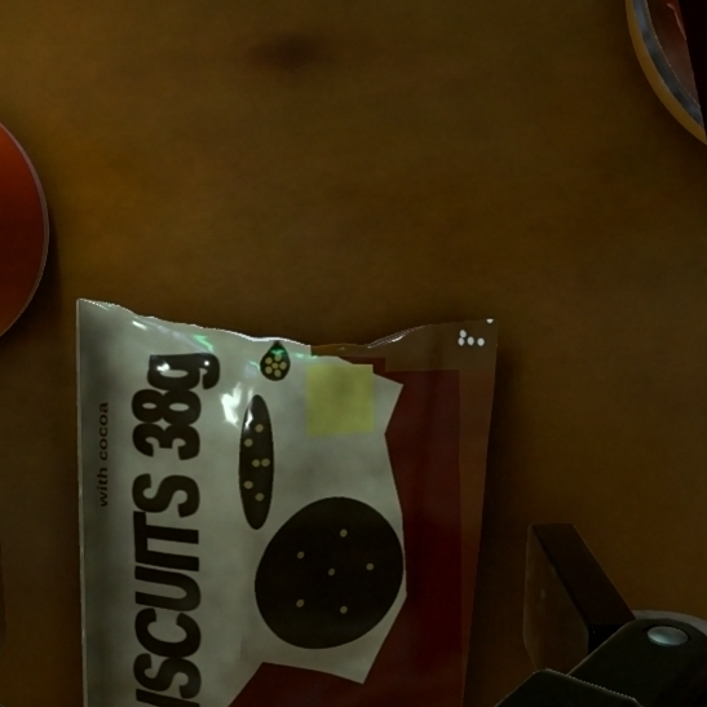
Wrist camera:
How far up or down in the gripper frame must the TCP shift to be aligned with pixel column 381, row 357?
up 3.3 cm
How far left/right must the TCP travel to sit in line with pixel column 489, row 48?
right 4.0 cm
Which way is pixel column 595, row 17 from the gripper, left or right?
right
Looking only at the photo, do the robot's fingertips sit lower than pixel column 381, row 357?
yes
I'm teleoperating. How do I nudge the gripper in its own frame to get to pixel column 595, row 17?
right 5.8 cm, up 9.1 cm, forward 2.1 cm
